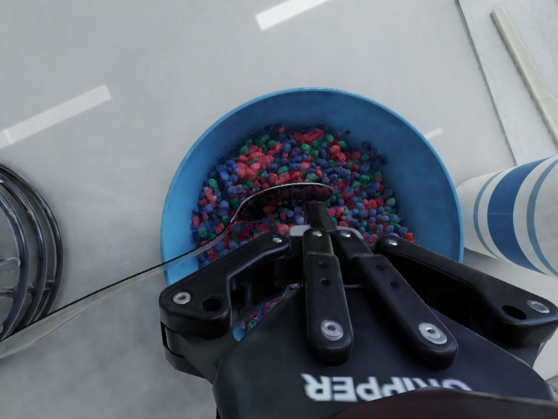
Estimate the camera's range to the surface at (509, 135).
approx. 239 mm
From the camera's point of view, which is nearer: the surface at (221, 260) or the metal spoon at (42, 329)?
the surface at (221, 260)
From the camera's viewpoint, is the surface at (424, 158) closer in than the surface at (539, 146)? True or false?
true
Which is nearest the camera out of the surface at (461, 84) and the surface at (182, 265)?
the surface at (182, 265)
